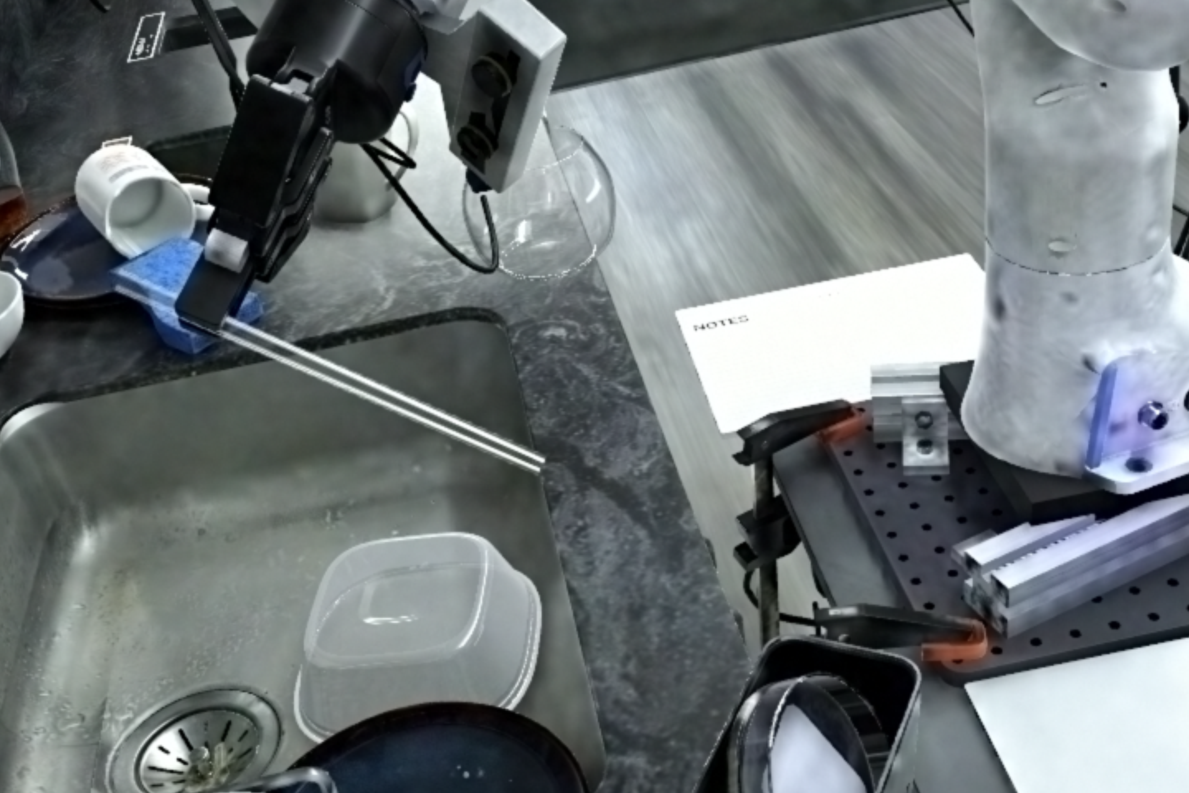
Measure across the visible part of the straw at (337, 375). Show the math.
Physical span ~ 20.5 cm
Edge pixels: (114, 277), (541, 465)
Span in the image = sqrt((541 - 114)**2 + (465 - 277)**2) = 467 px
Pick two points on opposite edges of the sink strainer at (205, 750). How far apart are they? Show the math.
Physical span ~ 8.3 cm
Edge pixels: (138, 766), (258, 738)
Span in the image = sqrt((258 - 138)**2 + (766 - 738)**2) = 123 px
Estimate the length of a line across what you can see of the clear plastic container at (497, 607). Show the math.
Physical span ~ 17.4 cm
Edge pixels: (302, 649), (541, 608)
Span in the image = sqrt((541 - 302)**2 + (649 - 608)**2) = 242 px
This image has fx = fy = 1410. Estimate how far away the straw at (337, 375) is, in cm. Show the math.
Depth = focal length * physical span / span in the image = 1410 * 20.5 / 467 = 61.9 cm
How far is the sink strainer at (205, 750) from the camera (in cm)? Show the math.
Depth = focal length * physical span / span in the image = 1410 * 8.3 / 123 = 95.1 cm
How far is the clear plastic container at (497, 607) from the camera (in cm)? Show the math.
Depth = focal length * physical span / span in the image = 1410 * 17.4 / 242 = 101.4 cm
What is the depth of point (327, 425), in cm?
115.9
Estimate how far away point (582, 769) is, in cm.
85.5
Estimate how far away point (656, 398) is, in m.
2.54
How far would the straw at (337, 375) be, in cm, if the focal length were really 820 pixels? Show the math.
Depth = focal length * physical span / span in the image = 820 * 20.5 / 467 = 36.0 cm
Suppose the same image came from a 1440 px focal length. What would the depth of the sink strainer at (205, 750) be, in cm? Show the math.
Depth = focal length * physical span / span in the image = 1440 * 8.3 / 123 = 97.2 cm
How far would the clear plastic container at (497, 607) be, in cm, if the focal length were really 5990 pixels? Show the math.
Depth = focal length * physical span / span in the image = 5990 * 17.4 / 242 = 430.7 cm
